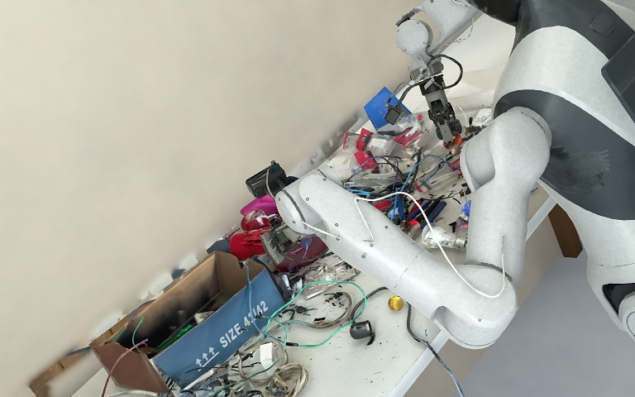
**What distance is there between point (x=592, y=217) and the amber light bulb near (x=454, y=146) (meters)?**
0.47 meters

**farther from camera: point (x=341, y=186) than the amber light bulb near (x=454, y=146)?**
No

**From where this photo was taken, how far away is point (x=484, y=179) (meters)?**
1.55 meters

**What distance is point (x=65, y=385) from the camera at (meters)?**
2.10 meters

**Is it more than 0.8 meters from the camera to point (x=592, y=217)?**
Yes

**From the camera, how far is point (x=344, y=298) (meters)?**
1.98 meters

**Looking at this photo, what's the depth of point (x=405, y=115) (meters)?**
2.51 meters

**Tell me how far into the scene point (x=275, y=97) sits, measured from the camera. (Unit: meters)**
2.51 meters

